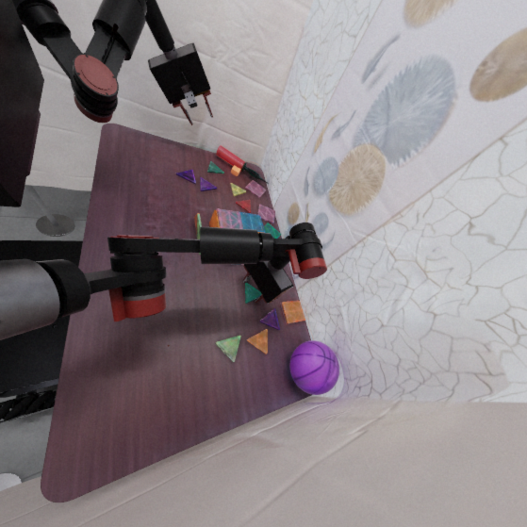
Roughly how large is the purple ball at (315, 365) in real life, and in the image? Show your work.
Real span ~ 13.1 cm
Opposite edges: (297, 385), (332, 349)
Apparent span = sqrt((332 - 297)**2 + (385 - 349)**2) = 50 px
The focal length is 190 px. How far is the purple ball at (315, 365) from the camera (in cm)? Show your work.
Distance = focal length * real span / apparent span = 190 * 13.1 / 50 = 49.8 cm
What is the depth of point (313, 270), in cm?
33.8
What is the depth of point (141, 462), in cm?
36.3
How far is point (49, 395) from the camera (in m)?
0.762
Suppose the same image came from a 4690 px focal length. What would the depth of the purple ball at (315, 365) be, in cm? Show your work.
Distance = focal length * real span / apparent span = 4690 * 13.1 / 50 = 1228.8 cm
